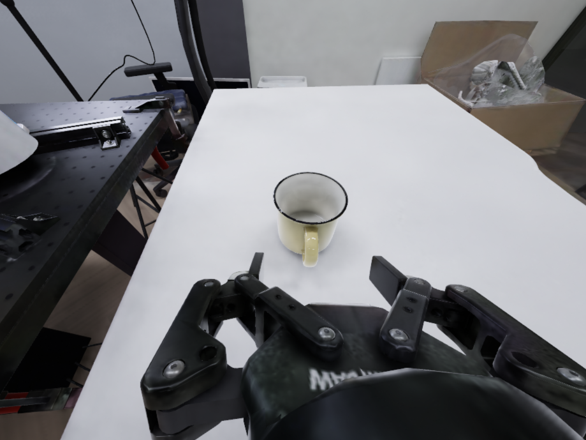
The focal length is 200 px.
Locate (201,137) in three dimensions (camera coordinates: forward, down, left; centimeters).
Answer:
(50.3, -21.3, 24.0)

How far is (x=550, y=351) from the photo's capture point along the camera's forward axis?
0.075m

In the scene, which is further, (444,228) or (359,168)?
(359,168)

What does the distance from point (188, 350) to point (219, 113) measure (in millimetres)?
668

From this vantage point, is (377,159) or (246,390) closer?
(246,390)

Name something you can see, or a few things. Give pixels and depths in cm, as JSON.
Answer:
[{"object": "yellow mug", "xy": [298, 210], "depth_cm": 33.7}]

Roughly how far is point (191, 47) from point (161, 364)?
4.137ft

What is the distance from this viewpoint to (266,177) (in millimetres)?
410

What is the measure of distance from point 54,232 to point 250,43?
1786 mm

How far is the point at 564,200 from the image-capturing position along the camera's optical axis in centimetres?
39.9

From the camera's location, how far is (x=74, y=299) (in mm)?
913

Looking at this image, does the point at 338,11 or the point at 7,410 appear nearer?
the point at 7,410

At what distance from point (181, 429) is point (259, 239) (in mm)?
260

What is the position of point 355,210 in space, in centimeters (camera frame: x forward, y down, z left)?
(36.2, -1.7, -11.0)

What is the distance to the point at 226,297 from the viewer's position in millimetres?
102

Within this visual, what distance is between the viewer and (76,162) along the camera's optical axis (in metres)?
0.310

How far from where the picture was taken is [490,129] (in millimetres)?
567

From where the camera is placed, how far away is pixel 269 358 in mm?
66
